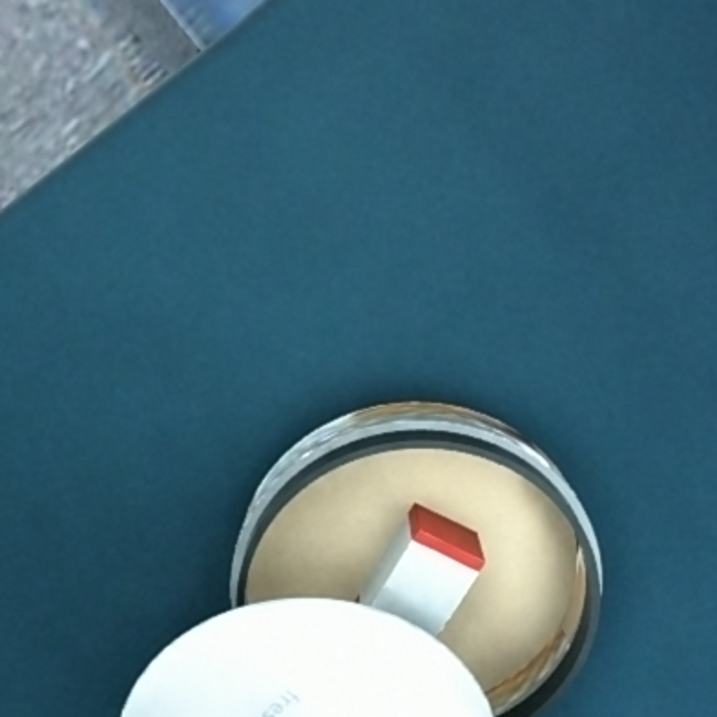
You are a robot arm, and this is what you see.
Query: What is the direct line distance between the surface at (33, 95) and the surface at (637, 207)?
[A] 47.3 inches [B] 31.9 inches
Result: B
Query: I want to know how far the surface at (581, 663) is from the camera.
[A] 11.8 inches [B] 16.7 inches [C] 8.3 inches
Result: C
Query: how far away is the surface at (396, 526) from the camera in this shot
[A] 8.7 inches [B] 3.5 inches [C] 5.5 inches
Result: A
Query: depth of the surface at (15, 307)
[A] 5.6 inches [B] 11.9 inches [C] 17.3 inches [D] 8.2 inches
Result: D
